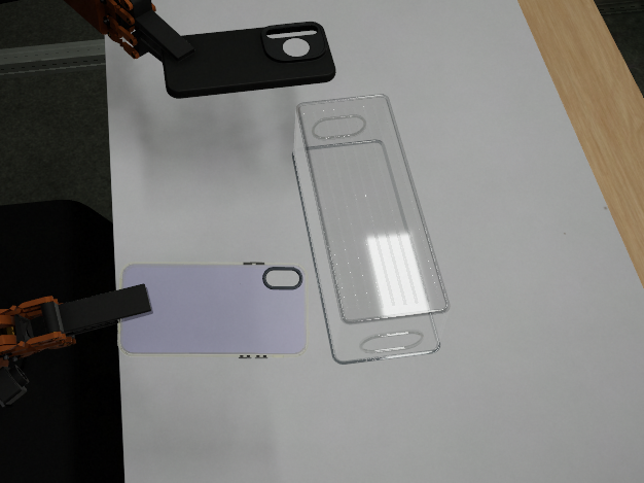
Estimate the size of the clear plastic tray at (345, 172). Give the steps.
Real size ≈ 26.5 cm
Edges: (344, 98), (396, 358)
Size in pixels = √((396 - 344)² + (358 - 98)²) = 265 px
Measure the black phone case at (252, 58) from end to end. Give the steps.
Real size ≈ 16.5 cm
Edges: (163, 68), (330, 50)
Size in pixels = √((330 - 163)² + (68 - 50)²) = 168 px
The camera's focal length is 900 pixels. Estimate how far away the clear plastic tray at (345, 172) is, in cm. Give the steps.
Depth = focal length × real size / size in pixels = 900 × 26.5 / 265 = 90.0 cm
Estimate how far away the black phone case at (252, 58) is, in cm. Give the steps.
Depth = focal length × real size / size in pixels = 900 × 16.5 / 168 = 88.4 cm
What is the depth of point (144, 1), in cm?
88.9
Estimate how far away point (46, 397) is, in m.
1.099
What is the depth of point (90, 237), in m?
1.233
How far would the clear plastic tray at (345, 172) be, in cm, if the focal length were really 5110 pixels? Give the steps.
Depth = focal length × real size / size in pixels = 5110 × 26.5 / 265 = 511.0 cm
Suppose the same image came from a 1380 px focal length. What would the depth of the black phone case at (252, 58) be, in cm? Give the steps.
Depth = focal length × real size / size in pixels = 1380 × 16.5 / 168 = 135.5 cm
